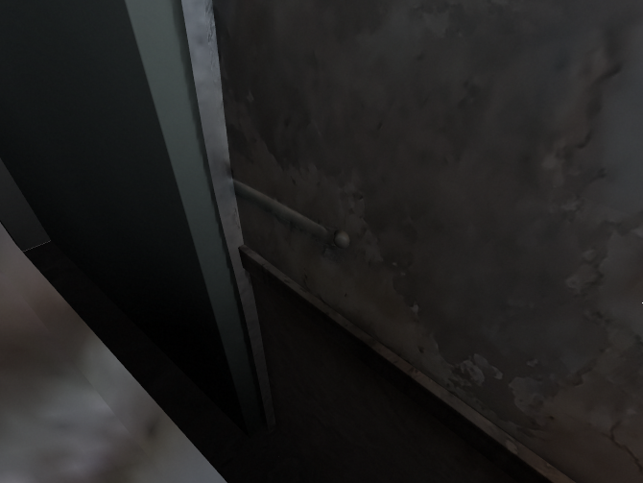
the point at (207, 221) distance from viewpoint:
0.8 meters
straight-line distance the point at (207, 221) to the point at (132, 281):
0.8 meters
the point at (23, 132) distance from viewpoint:
1.3 meters
camera depth of the point at (71, 232):
1.7 meters
distance between the point at (71, 232) and the point at (111, 255):
0.5 meters
the point at (81, 221) to the point at (107, 264) dist:
0.2 meters
the point at (81, 221) depth value:
1.4 meters
